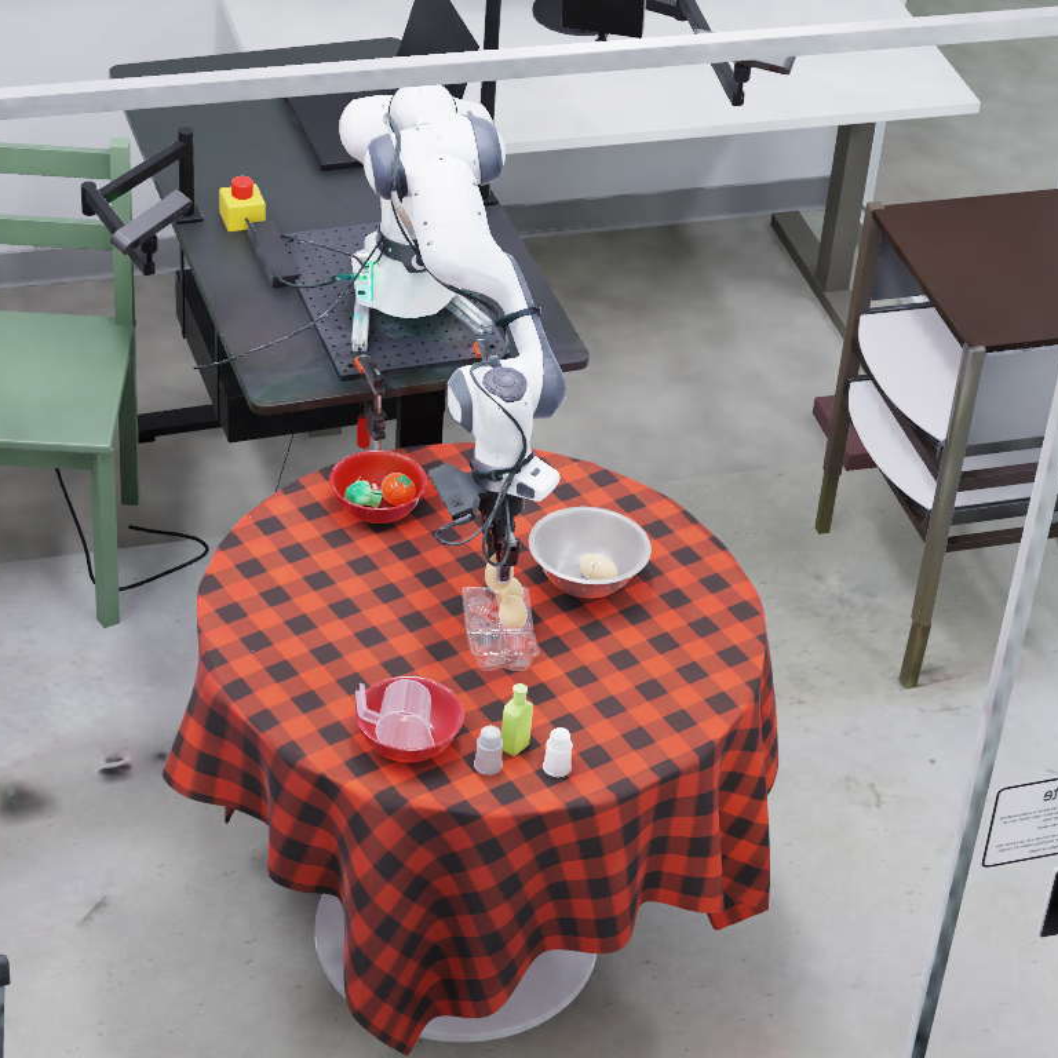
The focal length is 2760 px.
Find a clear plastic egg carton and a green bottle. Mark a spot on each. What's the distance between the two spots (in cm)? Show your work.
Clear plastic egg carton: pixel (496, 639), depth: about 433.1 cm
Green bottle: pixel (521, 721), depth: about 412.4 cm
Difference in the image plane: about 12.2 cm
Depth difference = 433.1 - 412.4 = 20.7 cm
Distance = sqrt(difference in the image plane^2 + depth difference^2) = sqrt(12.2^2 + 20.7^2) = 24.0 cm
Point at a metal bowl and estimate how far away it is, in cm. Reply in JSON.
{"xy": [551, 537], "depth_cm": 451.5}
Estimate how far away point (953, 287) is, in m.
5.167
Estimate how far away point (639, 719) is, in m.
4.250
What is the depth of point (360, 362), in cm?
471.9
